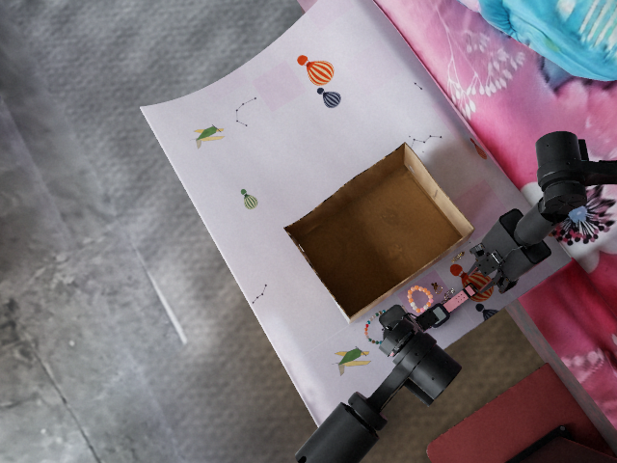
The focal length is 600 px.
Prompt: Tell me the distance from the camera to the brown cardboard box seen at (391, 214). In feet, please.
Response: 4.2 feet

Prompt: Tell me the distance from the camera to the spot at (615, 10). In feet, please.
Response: 3.8 feet

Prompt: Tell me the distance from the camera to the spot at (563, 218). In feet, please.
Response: 2.9 feet

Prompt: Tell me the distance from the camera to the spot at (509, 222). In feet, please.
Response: 3.2 feet

